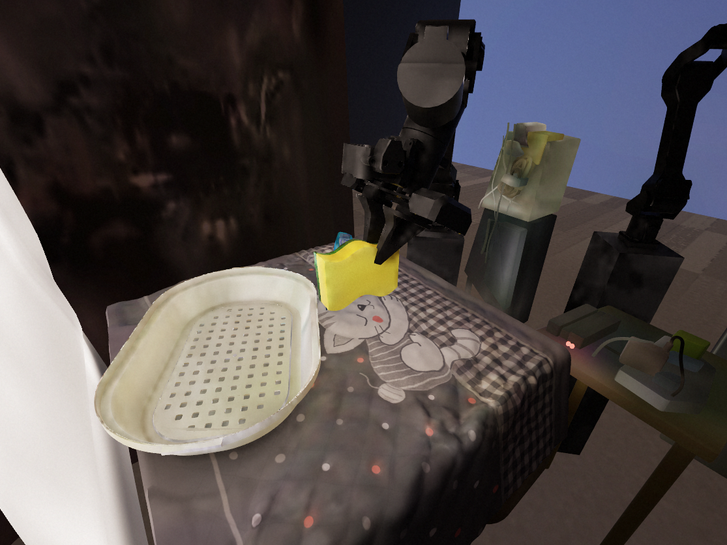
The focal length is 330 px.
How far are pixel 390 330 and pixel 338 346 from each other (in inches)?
3.36

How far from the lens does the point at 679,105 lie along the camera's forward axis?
2.286 feet

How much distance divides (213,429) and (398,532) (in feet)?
0.656

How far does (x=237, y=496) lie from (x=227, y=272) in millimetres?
335

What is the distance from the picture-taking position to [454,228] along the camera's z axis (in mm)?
329

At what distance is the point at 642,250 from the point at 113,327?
1083mm

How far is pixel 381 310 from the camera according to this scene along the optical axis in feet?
1.762

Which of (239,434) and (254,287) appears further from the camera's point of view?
(254,287)

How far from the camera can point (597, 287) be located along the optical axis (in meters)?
0.851

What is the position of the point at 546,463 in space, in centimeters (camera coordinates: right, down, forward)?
(56.9, 59.4, 102.5)

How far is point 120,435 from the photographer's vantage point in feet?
0.932

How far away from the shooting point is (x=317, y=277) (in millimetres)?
393

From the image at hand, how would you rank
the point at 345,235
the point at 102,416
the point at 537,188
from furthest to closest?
the point at 537,188 → the point at 345,235 → the point at 102,416

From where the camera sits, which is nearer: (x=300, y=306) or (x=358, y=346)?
(x=358, y=346)

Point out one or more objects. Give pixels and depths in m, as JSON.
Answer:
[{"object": "cream basket", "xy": [191, 383], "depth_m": 0.396}, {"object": "yellow sponge", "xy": [349, 273], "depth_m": 0.386}]

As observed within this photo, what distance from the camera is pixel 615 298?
0.826 meters

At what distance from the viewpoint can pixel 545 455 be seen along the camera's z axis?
0.459 meters

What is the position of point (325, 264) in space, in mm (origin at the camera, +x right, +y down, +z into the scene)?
(-41, -9, 364)
